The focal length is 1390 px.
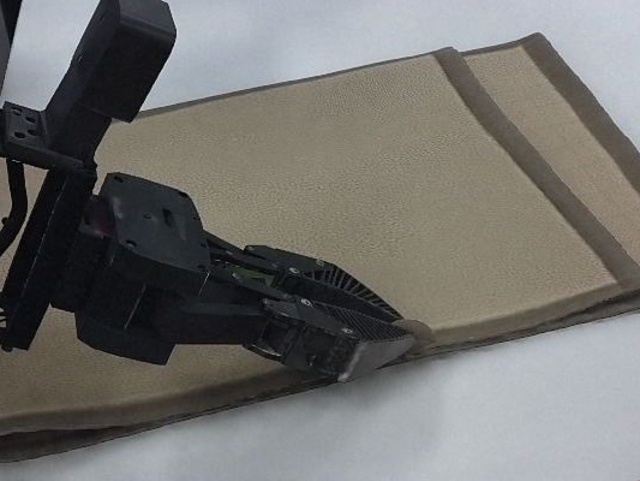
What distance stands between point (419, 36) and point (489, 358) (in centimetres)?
39.7

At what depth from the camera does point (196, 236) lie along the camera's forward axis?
2.169 feet

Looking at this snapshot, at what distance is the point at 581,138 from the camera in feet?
2.945

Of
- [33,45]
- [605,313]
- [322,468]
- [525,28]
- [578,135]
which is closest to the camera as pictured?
[322,468]

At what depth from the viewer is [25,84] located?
41.97 inches

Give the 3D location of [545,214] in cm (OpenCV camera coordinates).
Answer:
(13.4, -1.5, 82.3)

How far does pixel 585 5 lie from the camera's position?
3.527 feet

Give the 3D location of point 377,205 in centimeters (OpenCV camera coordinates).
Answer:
(3.5, -2.2, 84.7)

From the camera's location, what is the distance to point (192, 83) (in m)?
1.036

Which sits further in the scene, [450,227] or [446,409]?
[450,227]

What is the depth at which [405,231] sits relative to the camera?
82.0cm

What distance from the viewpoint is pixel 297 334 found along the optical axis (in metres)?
0.668

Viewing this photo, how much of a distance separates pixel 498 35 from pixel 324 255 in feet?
1.044

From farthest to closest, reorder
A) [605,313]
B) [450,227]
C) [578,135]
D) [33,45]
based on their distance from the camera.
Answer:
[33,45] > [578,135] > [450,227] > [605,313]

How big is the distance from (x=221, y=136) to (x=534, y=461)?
37.2 cm

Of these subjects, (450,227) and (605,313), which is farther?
(450,227)

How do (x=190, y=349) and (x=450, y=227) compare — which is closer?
(x=190, y=349)

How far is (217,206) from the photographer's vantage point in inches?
34.10

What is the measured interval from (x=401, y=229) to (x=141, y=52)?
277mm

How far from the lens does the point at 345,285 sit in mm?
722

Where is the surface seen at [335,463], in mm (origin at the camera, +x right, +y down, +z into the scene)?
(8, 108, 675)

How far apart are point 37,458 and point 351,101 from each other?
0.373 metres
